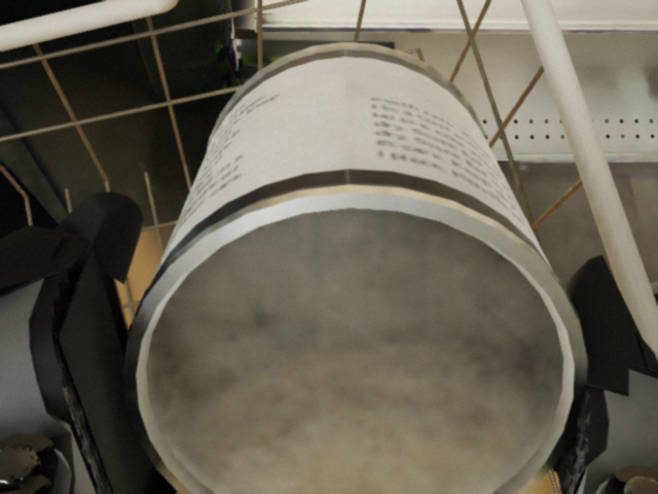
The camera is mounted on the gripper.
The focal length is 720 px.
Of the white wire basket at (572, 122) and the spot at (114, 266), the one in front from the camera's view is the spot at (114, 266).
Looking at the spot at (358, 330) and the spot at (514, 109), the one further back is the spot at (514, 109).
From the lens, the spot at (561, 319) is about 97 mm away.
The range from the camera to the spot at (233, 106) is 153 mm.
